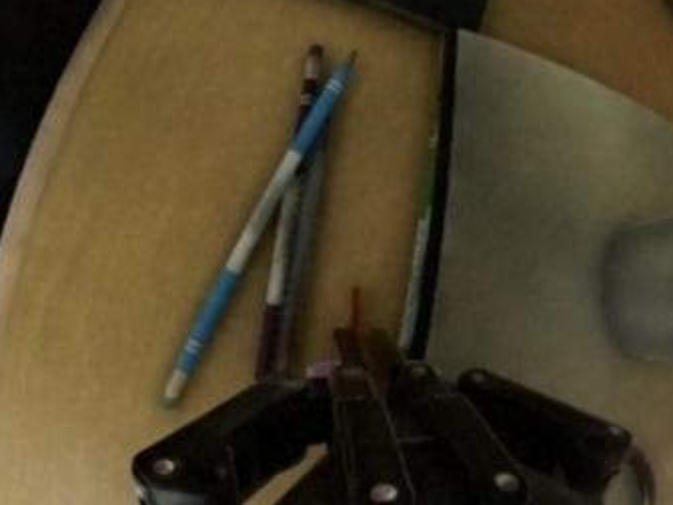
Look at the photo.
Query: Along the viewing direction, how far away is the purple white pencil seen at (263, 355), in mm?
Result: 178 millimeters.
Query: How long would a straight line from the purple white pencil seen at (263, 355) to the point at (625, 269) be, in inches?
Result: 7 inches.
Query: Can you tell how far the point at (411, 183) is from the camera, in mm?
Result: 203 millimeters.
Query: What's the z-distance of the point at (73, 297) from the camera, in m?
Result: 0.18 meters.
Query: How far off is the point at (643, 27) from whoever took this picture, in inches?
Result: 10 inches.
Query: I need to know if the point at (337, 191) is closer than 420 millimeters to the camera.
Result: Yes.
